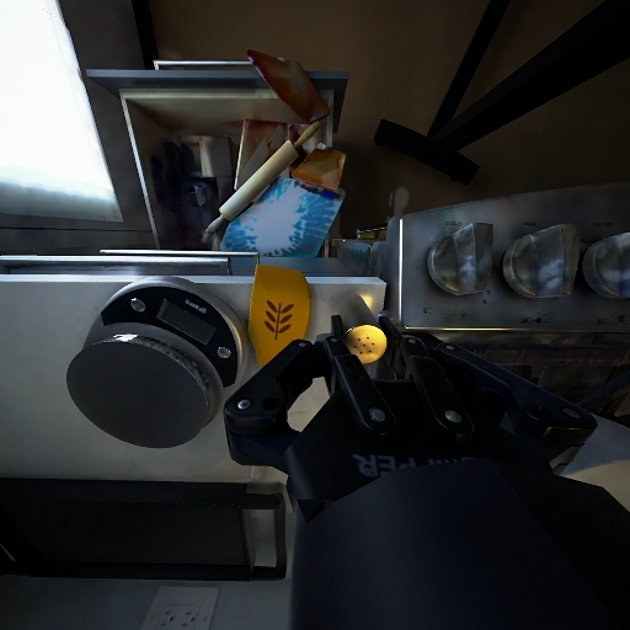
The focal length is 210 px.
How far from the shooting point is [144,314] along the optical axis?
0.666ft

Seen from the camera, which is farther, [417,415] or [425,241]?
[425,241]

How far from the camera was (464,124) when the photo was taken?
0.573 m

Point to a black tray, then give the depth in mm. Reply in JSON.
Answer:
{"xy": [101, 532], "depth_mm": 349}

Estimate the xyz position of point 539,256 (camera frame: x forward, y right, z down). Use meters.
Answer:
(0.173, 0.187, -0.049)

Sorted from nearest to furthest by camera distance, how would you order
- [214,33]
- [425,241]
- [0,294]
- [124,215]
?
1. [425,241]
2. [0,294]
3. [124,215]
4. [214,33]

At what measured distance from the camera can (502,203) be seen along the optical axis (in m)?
0.193

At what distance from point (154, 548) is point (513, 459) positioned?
581mm

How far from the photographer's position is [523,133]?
89.2 centimetres

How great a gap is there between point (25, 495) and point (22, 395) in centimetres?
16.4

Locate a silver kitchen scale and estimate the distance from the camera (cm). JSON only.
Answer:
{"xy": [165, 348], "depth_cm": 20.4}

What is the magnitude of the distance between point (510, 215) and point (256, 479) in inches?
18.14

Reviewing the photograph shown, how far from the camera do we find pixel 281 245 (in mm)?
738

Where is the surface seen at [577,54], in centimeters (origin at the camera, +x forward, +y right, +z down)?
(33.5, 42.2, -41.8)

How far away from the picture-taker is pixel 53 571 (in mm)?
376

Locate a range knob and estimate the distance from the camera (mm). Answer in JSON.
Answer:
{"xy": [469, 246], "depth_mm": 162}

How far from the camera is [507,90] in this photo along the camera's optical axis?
0.447 metres

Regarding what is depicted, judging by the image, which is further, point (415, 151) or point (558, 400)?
point (415, 151)

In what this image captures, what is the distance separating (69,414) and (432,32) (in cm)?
151.1

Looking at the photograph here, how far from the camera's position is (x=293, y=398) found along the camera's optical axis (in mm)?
109
